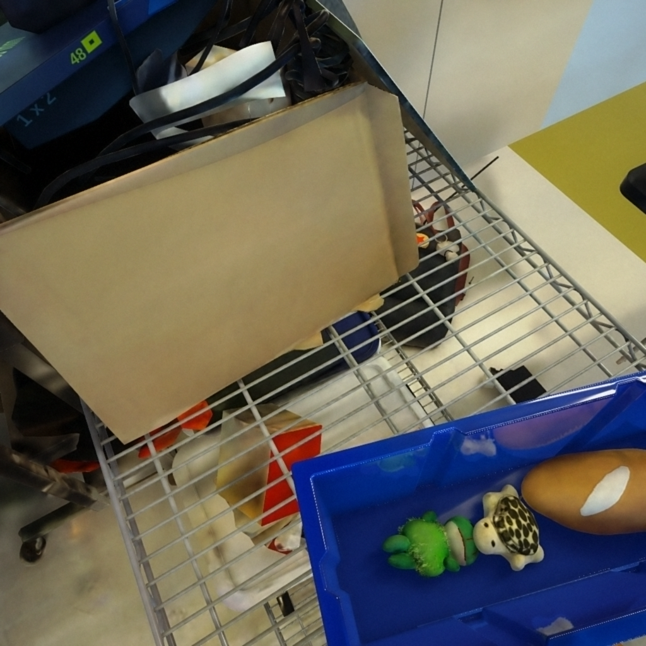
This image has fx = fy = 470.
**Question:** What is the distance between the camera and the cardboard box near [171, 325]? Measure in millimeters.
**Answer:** 423 mm.

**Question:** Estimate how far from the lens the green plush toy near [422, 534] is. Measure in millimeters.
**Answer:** 367 mm.

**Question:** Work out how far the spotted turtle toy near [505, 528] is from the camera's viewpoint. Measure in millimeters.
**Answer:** 362 mm.

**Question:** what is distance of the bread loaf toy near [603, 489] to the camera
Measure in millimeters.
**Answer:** 357 mm.

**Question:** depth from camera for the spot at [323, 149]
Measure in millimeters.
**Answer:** 412 mm.

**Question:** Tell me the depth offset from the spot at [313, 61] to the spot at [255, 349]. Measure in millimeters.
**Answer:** 125 mm.

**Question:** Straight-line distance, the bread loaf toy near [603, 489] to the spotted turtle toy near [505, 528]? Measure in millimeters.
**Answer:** 80 mm.

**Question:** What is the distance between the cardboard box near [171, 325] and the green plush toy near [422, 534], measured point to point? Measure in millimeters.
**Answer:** 278 mm.

